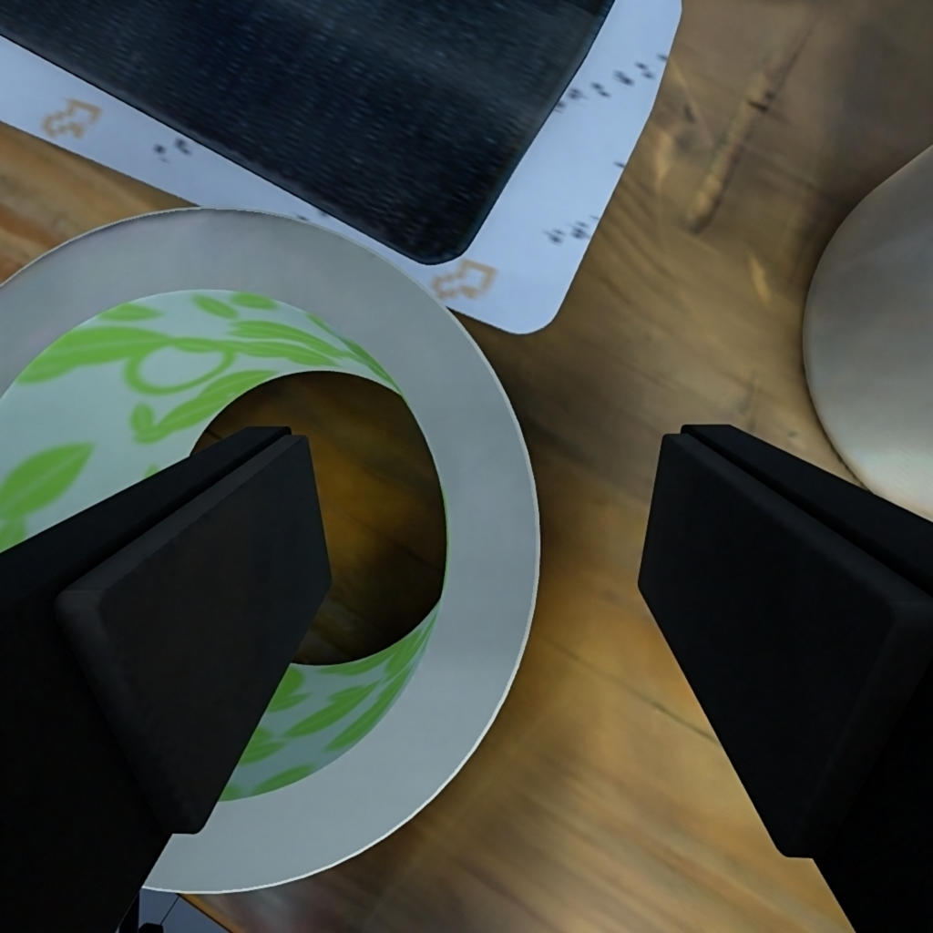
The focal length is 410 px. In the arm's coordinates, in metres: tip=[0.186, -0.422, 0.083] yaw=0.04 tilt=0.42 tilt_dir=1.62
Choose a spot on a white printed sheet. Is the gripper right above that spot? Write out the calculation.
White printed sheet: pixel (614, 82)
Spot straight below the gripper: (483, 500)
Offset right in the picture ≈ 0.034 m
Offset up in the picture ≈ 0.109 m
Picture right, in the arm's axes = (cos(yaw), sin(yaw)) = (cos(0.04), sin(0.04)) = (0.999, 0.040)
Picture up, in the arm's axes = (-sin(yaw), cos(yaw)) = (-0.040, 0.999)
Move = offset right × picture right + offset up × picture up = 0.034 × (0.999, 0.040) + 0.109 × (-0.040, 0.999) = (0.030, 0.110) m
New position = tip + move = (0.186, -0.422) + (0.030, 0.110) = (0.216, -0.312) m
Distance to move = √(0.030² + 0.110²) = 0.114 m
Lined up (within 0.02 m)? 0.114 ≥ 0.02, so no
